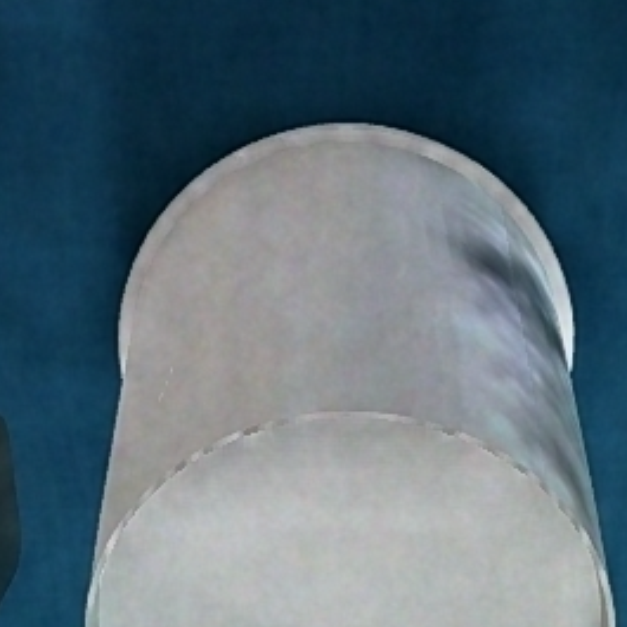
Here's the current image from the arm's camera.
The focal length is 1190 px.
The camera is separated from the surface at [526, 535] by 114 mm.
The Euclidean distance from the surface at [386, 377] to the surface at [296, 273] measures 28 mm.
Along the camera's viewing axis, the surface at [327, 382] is 111 mm out.
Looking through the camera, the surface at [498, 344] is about 129 mm away.
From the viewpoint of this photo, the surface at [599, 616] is 117 mm away.
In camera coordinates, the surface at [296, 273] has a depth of 136 mm.
